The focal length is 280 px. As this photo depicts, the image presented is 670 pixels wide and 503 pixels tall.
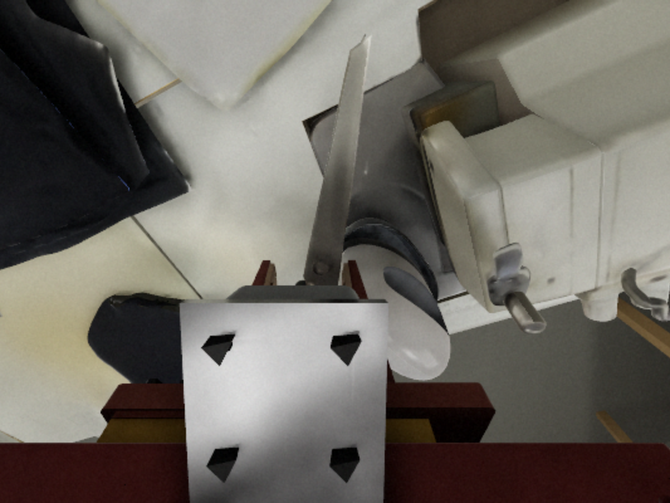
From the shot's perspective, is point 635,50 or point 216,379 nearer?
point 216,379

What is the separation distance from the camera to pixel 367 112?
0.221m

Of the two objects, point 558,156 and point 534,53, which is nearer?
point 558,156

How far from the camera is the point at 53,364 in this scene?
0.337 m

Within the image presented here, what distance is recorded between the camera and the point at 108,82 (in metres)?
0.170

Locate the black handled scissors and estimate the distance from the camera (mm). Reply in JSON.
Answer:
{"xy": [333, 205], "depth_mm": 107}

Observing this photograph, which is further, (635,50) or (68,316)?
(68,316)

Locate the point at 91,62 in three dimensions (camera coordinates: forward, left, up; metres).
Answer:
(0.162, 0.148, 0.114)

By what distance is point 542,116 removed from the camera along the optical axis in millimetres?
159

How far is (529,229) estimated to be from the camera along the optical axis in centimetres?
15.3

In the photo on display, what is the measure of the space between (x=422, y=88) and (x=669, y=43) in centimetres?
12.2

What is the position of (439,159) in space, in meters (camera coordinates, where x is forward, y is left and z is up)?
(0.163, -0.058, 0.052)

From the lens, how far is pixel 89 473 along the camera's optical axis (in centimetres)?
4.6

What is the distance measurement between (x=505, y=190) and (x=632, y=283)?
0.093 meters

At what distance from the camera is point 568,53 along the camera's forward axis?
16.6cm

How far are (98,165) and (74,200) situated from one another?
3.6cm

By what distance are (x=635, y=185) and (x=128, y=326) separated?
0.408m

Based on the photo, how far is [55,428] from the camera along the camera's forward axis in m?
0.408
